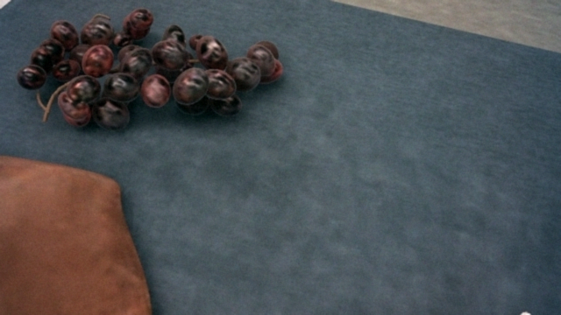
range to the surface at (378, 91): 45.5 centimetres
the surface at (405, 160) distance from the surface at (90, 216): 18.5 centimetres
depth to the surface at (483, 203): 38.5 centimetres
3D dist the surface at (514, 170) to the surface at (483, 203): 3.9 centimetres
